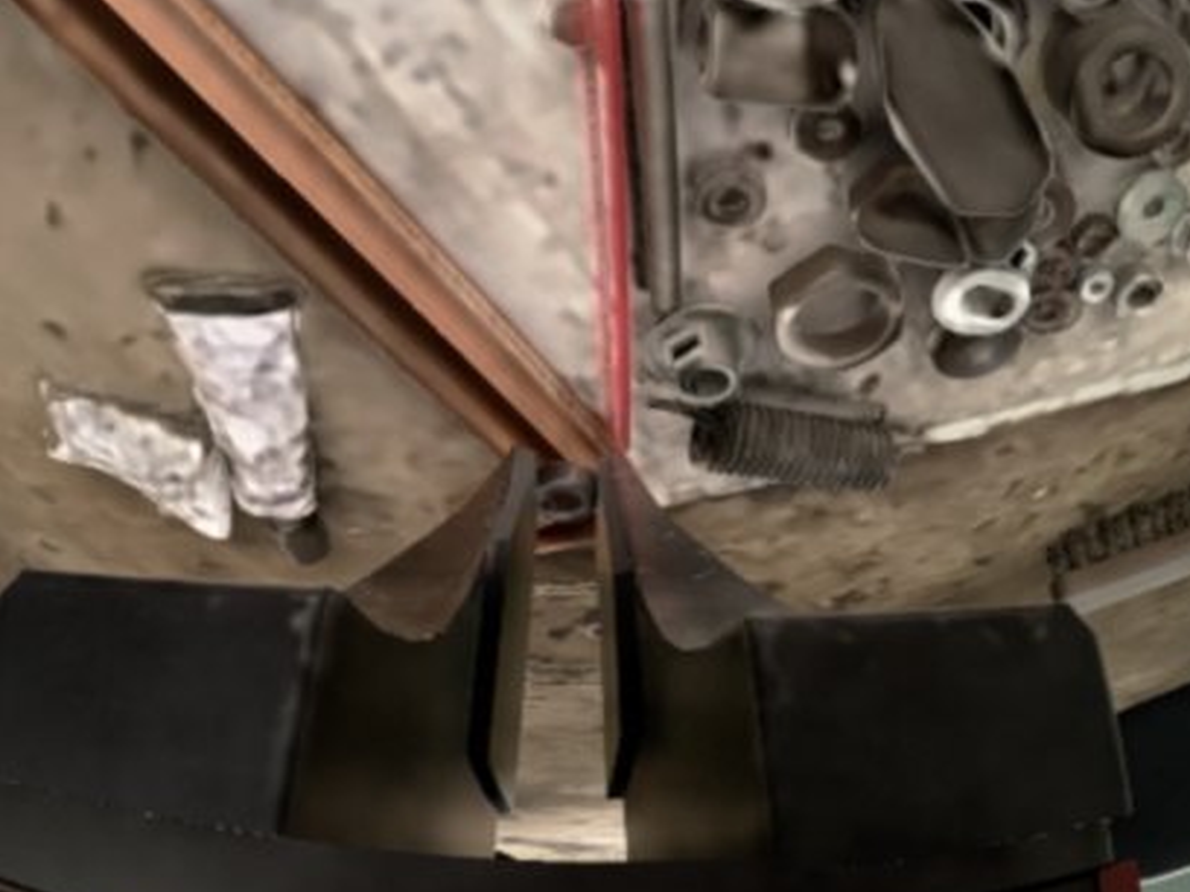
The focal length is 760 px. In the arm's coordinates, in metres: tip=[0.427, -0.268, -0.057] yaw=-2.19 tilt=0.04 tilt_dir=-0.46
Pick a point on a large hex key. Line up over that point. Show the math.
Large hex key: at (217, 77)
Where the gripper would land: (566, 355)
Error right in the picture ≈ -0.050 m
Error up in the picture ≈ 0.071 m
Picture right, in the arm's axes = (cos(yaw), sin(yaw)) = (cos(-2.19), sin(-2.19)) = (-0.580, -0.814)
Picture up, in the arm's axes = (-sin(yaw), cos(yaw)) = (0.814, -0.580)
Move = error right × picture right + error up × picture up = -0.050 × (-0.580, -0.814) + 0.071 × (0.814, -0.580) = (0.087, 0.000) m
Target = tip + move = (0.427, -0.268) + (0.087, 0.000) = (0.514, -0.268) m
Distance to move = √(0.087² + 0.000²) = 0.087 m
Lined up already (within 0.02 m)? 0.087 ≥ 0.02, so no
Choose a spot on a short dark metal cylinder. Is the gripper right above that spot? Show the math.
Short dark metal cylinder: at (780, 59)
Where the gripper would land: (566, 355)
Error right in the picture ≈ 0.027 m
Error up in the picture ≈ 0.074 m
Picture right, in the arm's axes = (cos(yaw), sin(yaw)) = (cos(-2.19), sin(-2.19)) = (-0.580, -0.814)
Picture up, in the arm's axes = (-sin(yaw), cos(yaw)) = (0.814, -0.580)
Move = error right × picture right + error up × picture up = 0.027 × (-0.580, -0.814) + 0.074 × (0.814, -0.580) = (0.045, -0.065) m
Target = tip + move = (0.427, -0.268) + (0.045, -0.065) = (0.472, -0.333) m
Distance to move = √(0.045² + (-0.065)²) = 0.079 m
Lined up (within 0.02 m)? 0.079 ≥ 0.02, so no
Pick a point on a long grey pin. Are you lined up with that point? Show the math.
Long grey pin: at (660, 249)
Where the gripper would land: (566, 355)
Error right in the picture ≈ 0.016 m
Error up in the picture ≈ 0.033 m
Picture right, in the arm's axes = (cos(yaw), sin(yaw)) = (cos(-2.19), sin(-2.19)) = (-0.580, -0.814)
Picture up, in the arm's axes = (-sin(yaw), cos(yaw)) = (0.814, -0.580)
Move = error right × picture right + error up × picture up = 0.016 × (-0.580, -0.814) + 0.033 × (0.814, -0.580) = (0.018, -0.032) m
Target = tip + move = (0.427, -0.268) + (0.018, -0.032) = (0.445, -0.300) m
Distance to move = √(0.018² + (-0.032)²) = 0.037 m
Lined up (within 0.02 m)? 0.037 ≥ 0.02, so no
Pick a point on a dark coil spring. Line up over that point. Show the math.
Dark coil spring: at (788, 438)
Where the gripper would land: (566, 355)
Error right in the picture ≈ 0.047 m
Error up in the picture ≈ -0.009 m
Picture right, in the arm's axes = (cos(yaw), sin(yaw)) = (cos(-2.19), sin(-2.19)) = (-0.580, -0.814)
Picture up, in the arm's axes = (-sin(yaw), cos(yaw)) = (0.814, -0.580)
Move = error right × picture right + error up × picture up = 0.047 × (-0.580, -0.814) + (-0.009) × (0.814, -0.580) = (-0.035, -0.033) m
Target = tip + move = (0.427, -0.268) + (-0.035, -0.033) = (0.392, -0.301) m
Distance to move = √((-0.035)² + (-0.033)²) = 0.048 m
Lined up already (within 0.02 m)? 0.048 ≥ 0.02, so no
